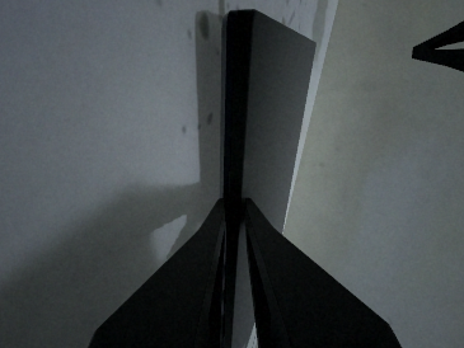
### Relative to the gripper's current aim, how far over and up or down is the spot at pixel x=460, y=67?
253 millimeters right and 42 millimeters up

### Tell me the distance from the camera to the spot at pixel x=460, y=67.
about 243 millimeters

